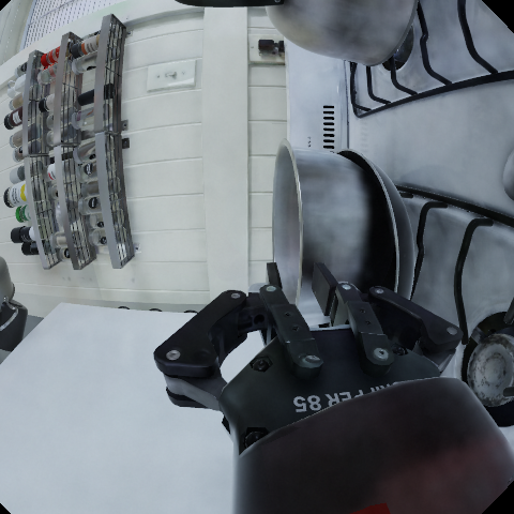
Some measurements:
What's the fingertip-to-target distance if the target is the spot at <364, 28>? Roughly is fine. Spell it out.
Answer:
nine inches
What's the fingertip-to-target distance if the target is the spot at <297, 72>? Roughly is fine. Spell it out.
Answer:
sixteen inches
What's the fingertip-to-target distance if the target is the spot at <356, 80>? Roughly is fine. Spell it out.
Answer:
fifteen inches
